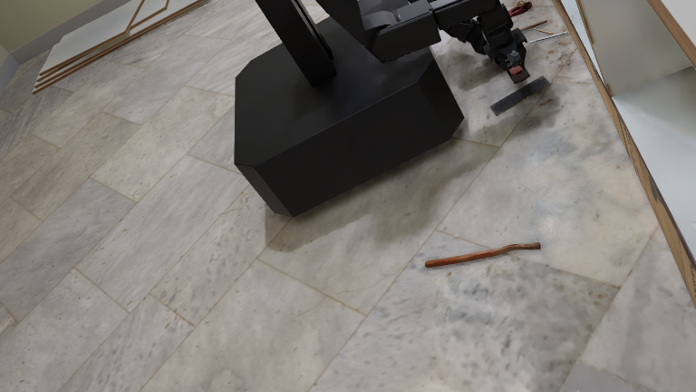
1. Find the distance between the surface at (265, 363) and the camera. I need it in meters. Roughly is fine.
1.7 m
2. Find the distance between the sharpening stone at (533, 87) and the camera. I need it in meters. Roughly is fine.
1.9 m
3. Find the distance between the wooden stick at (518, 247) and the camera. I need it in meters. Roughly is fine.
1.6 m
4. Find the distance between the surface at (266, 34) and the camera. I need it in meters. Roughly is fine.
3.1 m
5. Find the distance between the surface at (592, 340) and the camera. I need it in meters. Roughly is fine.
1.3 m
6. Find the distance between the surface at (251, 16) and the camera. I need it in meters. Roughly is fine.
3.3 m
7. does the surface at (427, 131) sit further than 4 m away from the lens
no
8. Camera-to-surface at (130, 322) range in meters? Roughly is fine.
2.1 m
